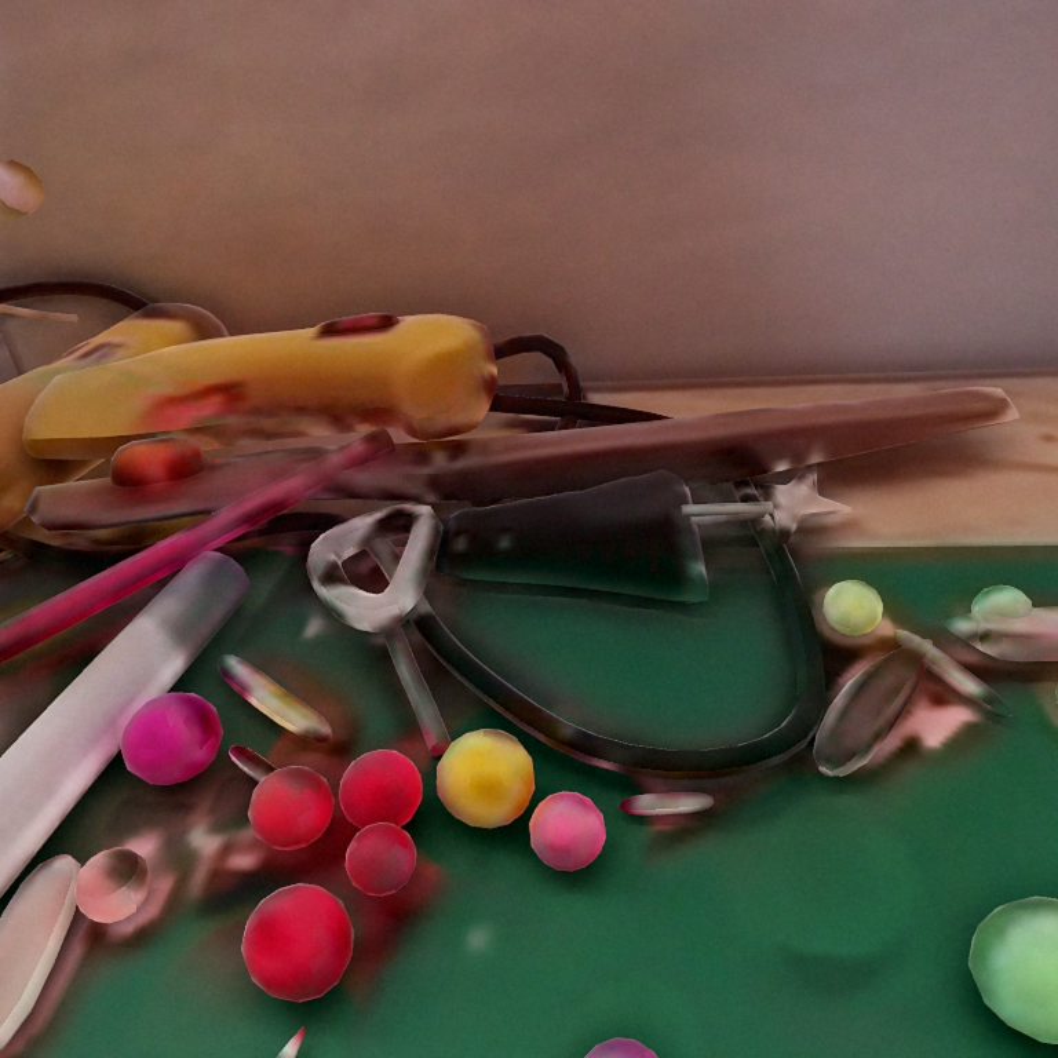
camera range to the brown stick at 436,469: 16.2 cm
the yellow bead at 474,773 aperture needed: 1.2 cm
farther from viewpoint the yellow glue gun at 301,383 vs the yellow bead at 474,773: the yellow glue gun
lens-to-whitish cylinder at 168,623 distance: 13.2 cm
